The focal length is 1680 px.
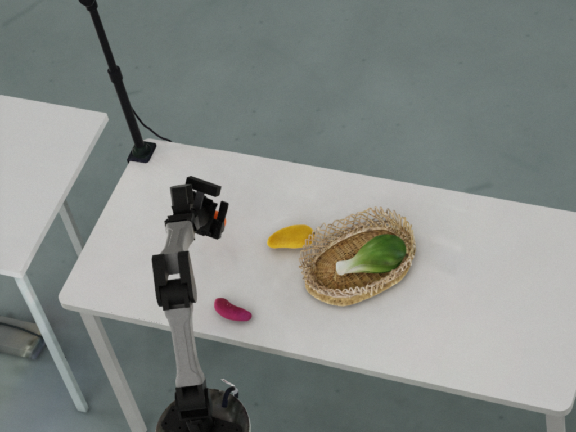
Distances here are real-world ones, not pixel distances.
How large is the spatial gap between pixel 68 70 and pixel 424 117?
53.21 inches

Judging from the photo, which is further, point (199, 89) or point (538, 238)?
point (199, 89)

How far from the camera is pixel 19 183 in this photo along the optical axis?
4784 millimetres

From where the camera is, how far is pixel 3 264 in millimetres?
4605

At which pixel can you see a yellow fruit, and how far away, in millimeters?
[287, 238], 4442 millimeters

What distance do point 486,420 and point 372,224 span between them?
806 millimetres

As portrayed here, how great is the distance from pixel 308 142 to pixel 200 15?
2.602ft

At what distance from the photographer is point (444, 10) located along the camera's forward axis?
19.727 feet

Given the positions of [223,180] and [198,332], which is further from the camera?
[223,180]

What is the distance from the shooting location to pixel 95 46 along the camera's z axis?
20.300 feet

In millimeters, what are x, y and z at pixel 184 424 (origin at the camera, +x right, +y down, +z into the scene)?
(-256, 519, 4168)

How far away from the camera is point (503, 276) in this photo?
4308 mm

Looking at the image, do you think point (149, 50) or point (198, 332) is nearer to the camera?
point (198, 332)

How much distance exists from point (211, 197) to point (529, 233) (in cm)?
88.4

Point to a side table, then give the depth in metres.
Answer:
(30, 168), 4.815 metres

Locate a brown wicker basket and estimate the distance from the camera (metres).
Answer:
[348,290], 4.280 metres

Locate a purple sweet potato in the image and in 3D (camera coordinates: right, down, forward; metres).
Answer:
(224, 309), at (-0.165, 0.242, 4.339)

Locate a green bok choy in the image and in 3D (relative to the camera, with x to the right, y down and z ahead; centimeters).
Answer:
(386, 255), at (25.2, 10.1, 431.7)

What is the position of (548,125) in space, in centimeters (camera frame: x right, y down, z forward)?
(86.7, -30.1, 559.5)

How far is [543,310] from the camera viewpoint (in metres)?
4.22

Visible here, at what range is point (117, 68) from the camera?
452.1cm

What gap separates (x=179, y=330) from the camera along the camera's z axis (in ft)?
13.24
